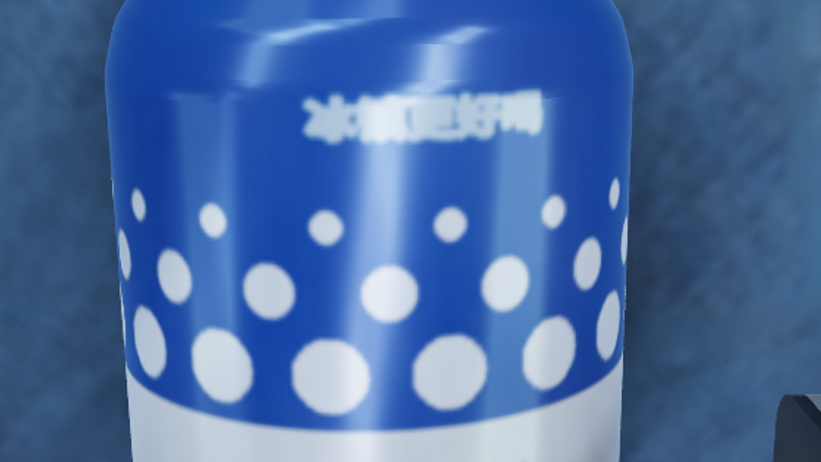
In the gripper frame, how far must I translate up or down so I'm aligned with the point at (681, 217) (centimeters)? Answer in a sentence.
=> Nudge it 1.5 cm up.
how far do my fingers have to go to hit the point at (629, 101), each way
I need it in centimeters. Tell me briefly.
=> 2.9 cm to the right, 3.9 cm up and 1.4 cm forward.
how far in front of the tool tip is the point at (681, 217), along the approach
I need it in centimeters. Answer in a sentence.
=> I'd say 5.8 cm.
